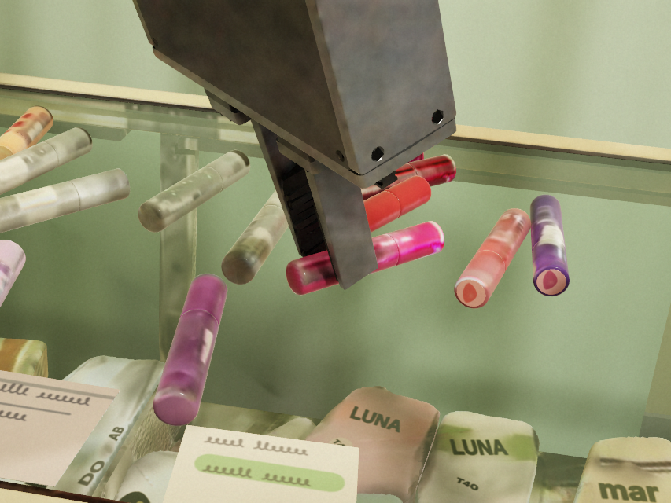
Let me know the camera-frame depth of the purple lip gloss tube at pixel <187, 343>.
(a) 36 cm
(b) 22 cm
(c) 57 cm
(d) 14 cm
a
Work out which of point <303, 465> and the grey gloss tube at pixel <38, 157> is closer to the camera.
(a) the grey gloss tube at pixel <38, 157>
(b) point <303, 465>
b
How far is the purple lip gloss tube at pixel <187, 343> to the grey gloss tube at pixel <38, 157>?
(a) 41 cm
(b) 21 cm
b
